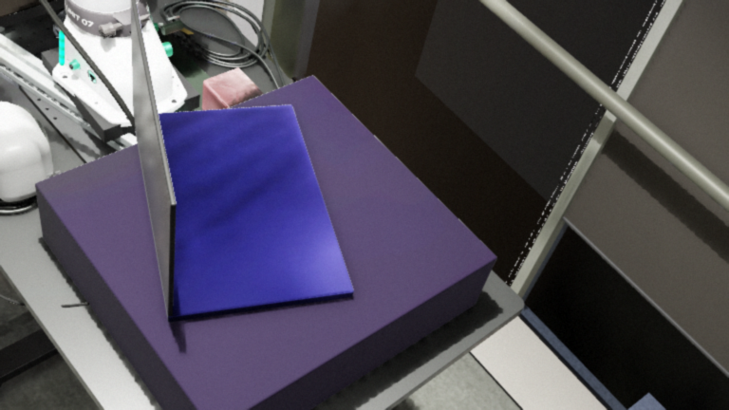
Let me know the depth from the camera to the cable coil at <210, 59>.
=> 1.58m
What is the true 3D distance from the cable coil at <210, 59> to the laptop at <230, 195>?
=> 0.46m
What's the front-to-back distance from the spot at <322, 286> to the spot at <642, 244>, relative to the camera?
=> 0.92m
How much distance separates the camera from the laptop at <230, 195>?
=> 1.21m
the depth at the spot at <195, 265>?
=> 1.12m
